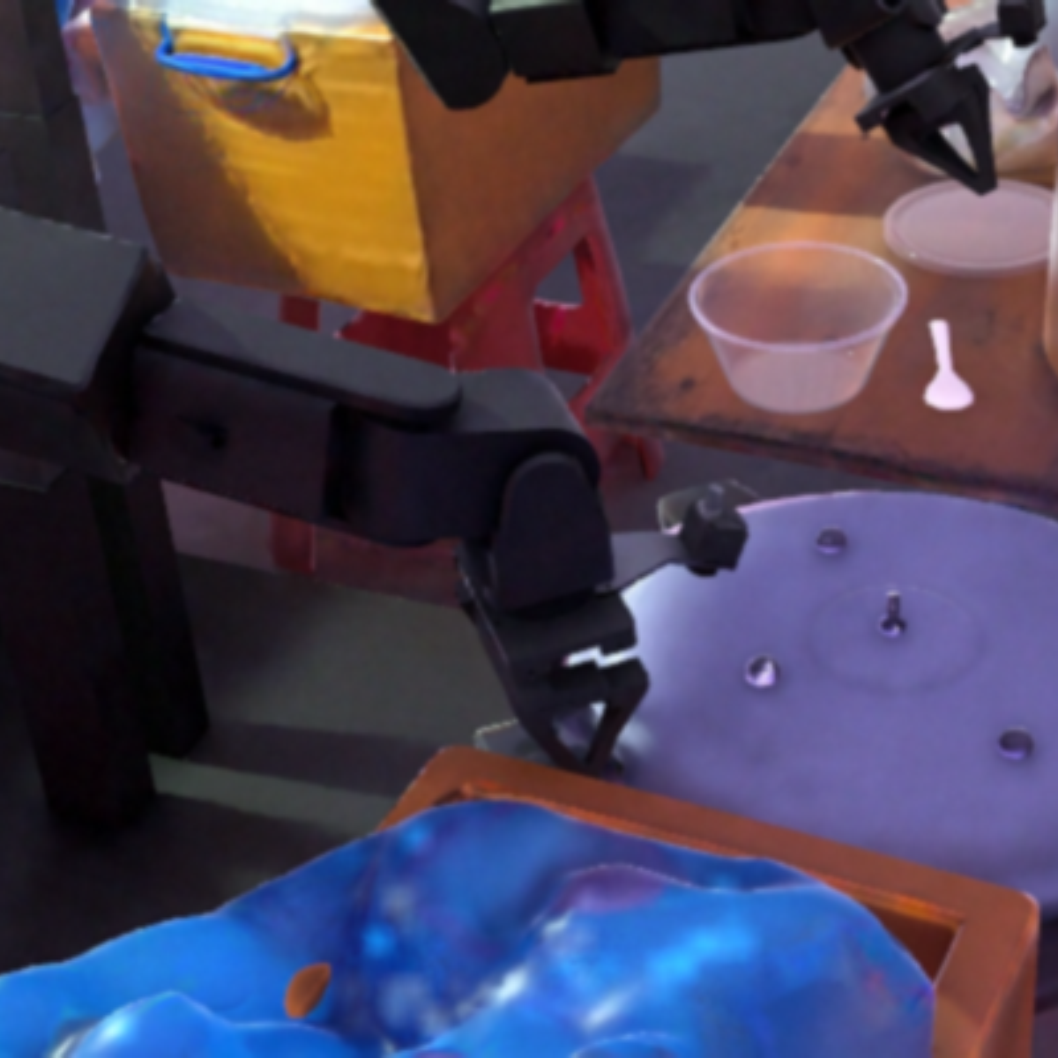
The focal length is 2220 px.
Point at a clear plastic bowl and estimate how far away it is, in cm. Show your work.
Location: (834, 321)
Opposite edges: (700, 326), (894, 326)
Size in the image = 894 - 700 = 194 px
True size: about 12.1 cm
Distance from the camera = focal length * true size / size in the image = 2220 * 12.1 / 194 = 138.5 cm
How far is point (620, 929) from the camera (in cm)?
89.1
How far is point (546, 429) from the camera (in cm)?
100.7
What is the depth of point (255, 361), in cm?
100.8
